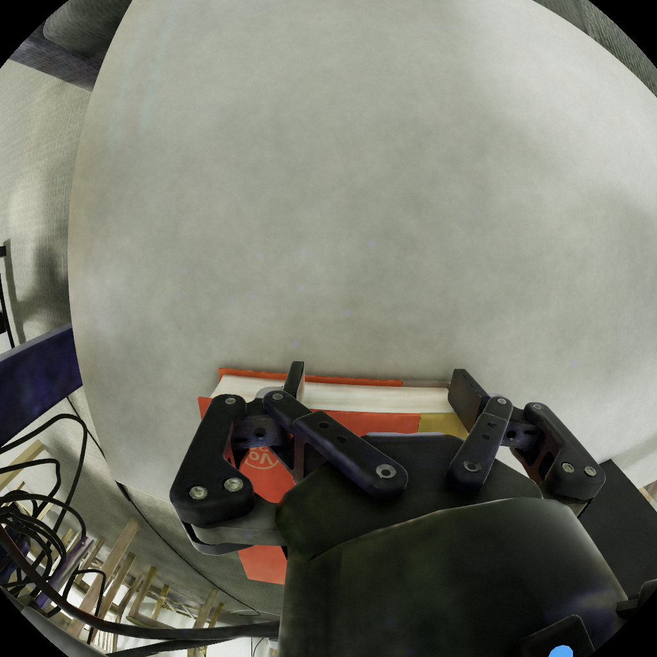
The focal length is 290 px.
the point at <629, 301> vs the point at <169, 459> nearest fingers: The point at <169, 459>
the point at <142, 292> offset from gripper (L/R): Left 0.161m
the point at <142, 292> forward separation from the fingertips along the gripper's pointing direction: 0.013m
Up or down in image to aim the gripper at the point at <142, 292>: Up
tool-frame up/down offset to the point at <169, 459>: Down 0.104m
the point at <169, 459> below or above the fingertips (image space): Below
